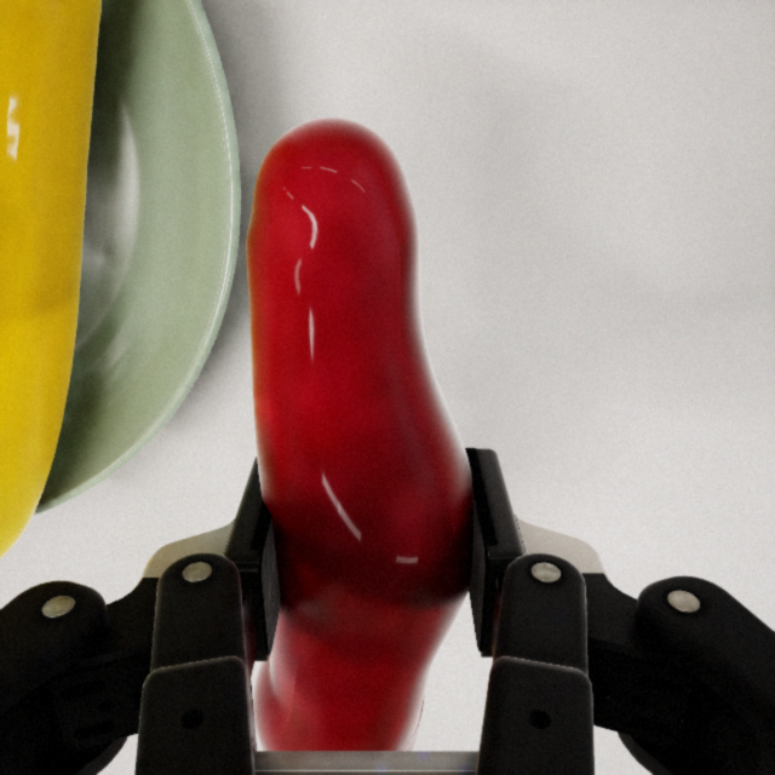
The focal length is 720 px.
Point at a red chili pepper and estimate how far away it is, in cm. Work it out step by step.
Location: (405, 489)
Edge pixels: (255, 435), (458, 432)
Size in pixels = sqrt((458 - 255)^2 + (435 - 432)^2) = 203 px
Physical size: about 3.6 cm
Depth = focal length * physical size / size in pixels = 720 * 3.6 / 203 = 12.8 cm
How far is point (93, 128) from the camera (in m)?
0.183
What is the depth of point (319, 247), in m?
0.111
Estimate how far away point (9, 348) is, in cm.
16.7
